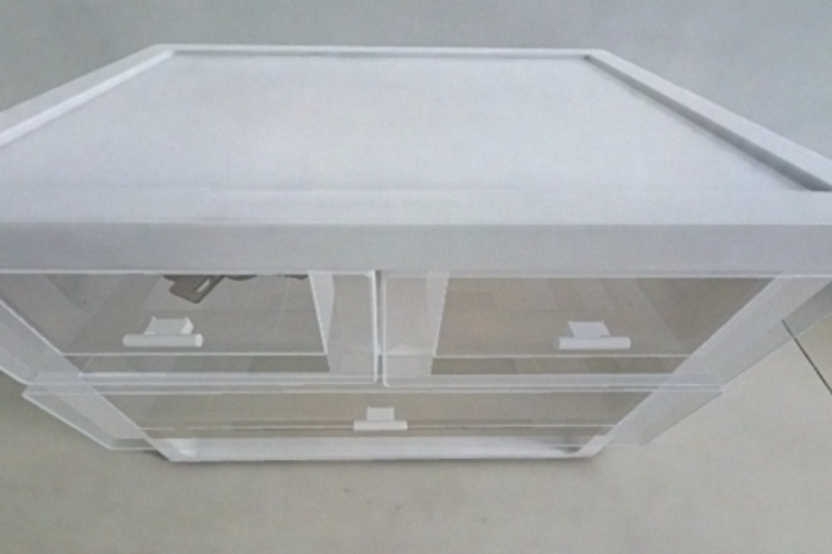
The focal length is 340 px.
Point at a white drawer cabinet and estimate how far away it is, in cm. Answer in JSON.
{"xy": [535, 222], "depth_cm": 10.2}
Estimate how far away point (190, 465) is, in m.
0.283
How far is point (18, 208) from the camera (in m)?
0.102
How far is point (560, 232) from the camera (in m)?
0.104
